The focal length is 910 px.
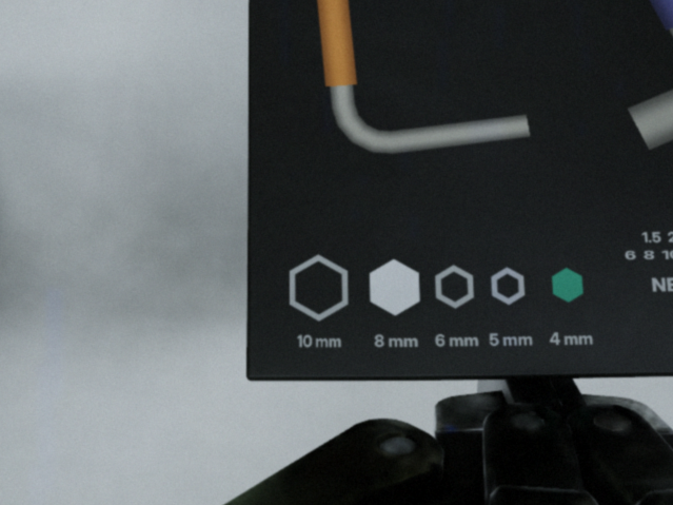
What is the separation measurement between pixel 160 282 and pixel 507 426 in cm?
18.8

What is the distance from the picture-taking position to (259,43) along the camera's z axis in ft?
0.50

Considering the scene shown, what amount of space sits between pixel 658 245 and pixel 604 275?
0.034ft

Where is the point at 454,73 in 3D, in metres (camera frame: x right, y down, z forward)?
(0.020, -0.030, 0.151)

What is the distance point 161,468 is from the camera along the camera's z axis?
0.31m

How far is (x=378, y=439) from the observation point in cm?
12.0

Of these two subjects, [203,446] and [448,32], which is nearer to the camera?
[448,32]

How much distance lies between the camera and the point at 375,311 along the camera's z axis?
0.467 feet

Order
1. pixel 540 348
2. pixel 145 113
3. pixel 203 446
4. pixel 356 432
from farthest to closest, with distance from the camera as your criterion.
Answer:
pixel 203 446, pixel 145 113, pixel 540 348, pixel 356 432

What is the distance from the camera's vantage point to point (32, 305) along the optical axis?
0.29 metres

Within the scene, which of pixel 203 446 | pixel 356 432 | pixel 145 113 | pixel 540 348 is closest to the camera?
pixel 356 432

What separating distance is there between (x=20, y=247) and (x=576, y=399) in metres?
0.21

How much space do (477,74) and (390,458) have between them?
6.8 cm

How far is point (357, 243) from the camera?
0.475 ft

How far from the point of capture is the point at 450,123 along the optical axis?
0.15 metres

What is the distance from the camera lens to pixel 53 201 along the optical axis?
0.934ft

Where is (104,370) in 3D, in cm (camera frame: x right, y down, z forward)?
(-7.6, 3.9, 30.0)

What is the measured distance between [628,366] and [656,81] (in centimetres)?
4.8

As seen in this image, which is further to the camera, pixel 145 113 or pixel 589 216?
pixel 145 113

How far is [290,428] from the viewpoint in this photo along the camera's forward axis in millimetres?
306

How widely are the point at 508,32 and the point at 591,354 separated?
0.182 feet

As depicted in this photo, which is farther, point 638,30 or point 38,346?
point 38,346

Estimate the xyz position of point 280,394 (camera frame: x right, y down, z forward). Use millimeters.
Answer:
(-19, 47, 303)
